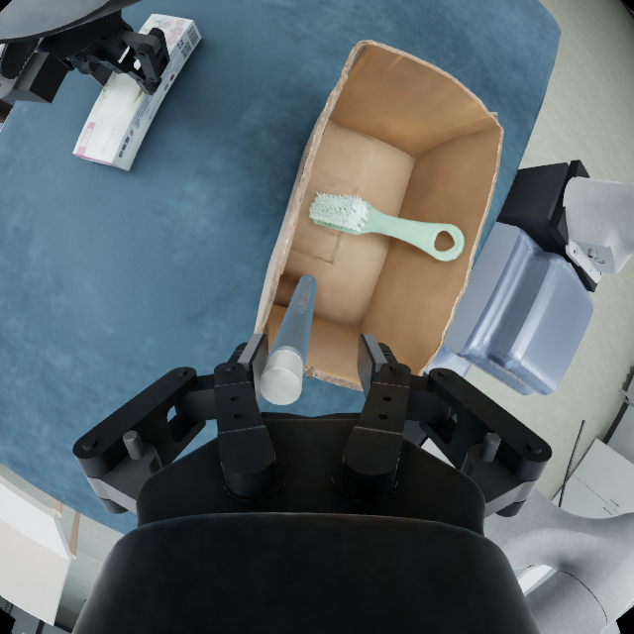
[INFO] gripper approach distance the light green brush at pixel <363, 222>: 14 cm.
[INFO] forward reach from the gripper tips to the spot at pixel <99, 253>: 16 cm.
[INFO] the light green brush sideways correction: 4 cm to the right.
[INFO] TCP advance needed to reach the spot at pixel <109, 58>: 5 cm.
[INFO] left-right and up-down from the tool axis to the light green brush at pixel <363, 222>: 4 cm to the right and 7 cm up.
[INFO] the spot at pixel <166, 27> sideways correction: 16 cm to the left.
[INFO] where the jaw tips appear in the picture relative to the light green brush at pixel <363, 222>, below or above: Below.
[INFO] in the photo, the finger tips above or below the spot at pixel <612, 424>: Above.
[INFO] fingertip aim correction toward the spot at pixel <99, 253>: 25 cm to the left and 5 cm up.
